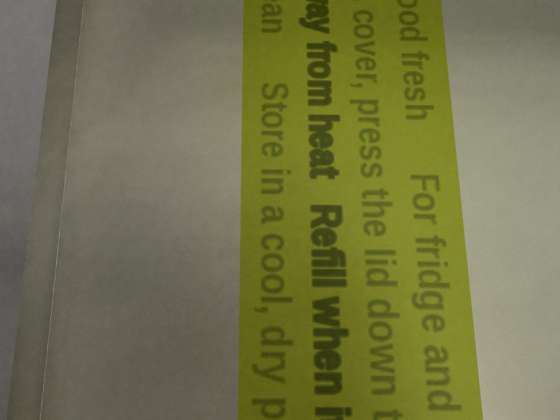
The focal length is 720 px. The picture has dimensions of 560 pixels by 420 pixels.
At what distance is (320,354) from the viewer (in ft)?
0.278

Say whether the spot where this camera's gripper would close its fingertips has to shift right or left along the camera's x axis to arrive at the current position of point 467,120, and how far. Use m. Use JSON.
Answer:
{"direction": "right", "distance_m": 0.021}

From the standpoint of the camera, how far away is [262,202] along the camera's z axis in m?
0.091

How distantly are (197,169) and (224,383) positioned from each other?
0.027 metres

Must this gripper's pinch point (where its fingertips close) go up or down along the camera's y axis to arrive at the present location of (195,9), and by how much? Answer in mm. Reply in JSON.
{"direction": "up", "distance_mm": 32}

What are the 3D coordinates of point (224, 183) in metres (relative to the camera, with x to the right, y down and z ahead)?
(-0.007, -0.003, 0.092)

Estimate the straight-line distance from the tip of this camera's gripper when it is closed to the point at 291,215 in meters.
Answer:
0.007

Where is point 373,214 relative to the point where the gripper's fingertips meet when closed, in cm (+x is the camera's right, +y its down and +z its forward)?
(0.8, -0.4, 0.6)

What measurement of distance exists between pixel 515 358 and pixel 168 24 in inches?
2.46

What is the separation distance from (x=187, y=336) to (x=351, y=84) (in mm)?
40

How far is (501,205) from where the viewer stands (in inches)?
3.65

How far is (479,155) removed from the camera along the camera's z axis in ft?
0.311

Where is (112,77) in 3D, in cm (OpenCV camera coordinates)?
(-2.2, -1.8, 9.6)

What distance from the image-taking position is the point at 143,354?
8.4 cm

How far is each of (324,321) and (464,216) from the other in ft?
0.074

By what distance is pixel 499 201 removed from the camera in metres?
0.093

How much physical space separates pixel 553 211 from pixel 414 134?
20 mm

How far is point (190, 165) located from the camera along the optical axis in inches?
3.64

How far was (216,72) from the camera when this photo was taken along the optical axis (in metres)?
0.097

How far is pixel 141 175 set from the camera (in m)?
0.092

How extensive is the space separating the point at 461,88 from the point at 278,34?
0.026m

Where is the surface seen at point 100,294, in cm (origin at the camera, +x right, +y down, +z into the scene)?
(-2.1, 1.0, 8.6)
